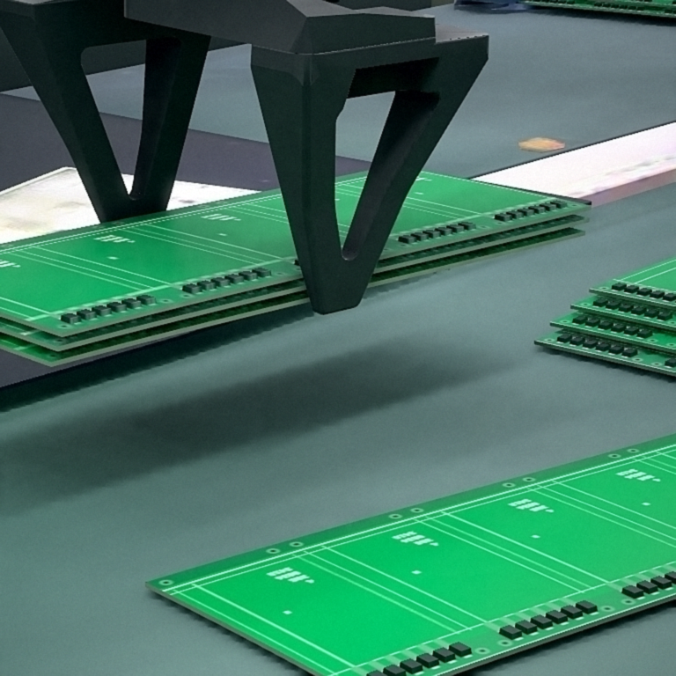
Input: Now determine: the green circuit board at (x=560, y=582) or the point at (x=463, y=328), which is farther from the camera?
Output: The point at (x=463, y=328)
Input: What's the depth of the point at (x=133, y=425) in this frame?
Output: 28.1 inches
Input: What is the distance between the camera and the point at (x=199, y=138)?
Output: 40.8 inches
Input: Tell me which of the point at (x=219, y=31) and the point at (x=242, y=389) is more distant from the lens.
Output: The point at (x=242, y=389)
